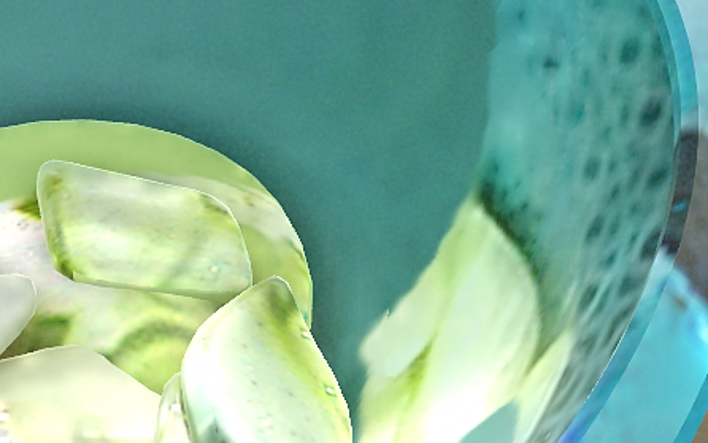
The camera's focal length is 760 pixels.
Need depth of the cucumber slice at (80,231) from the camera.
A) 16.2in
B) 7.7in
B
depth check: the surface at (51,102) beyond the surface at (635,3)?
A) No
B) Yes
B
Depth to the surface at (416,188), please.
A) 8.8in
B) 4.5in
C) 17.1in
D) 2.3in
A
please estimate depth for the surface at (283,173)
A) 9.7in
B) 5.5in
A
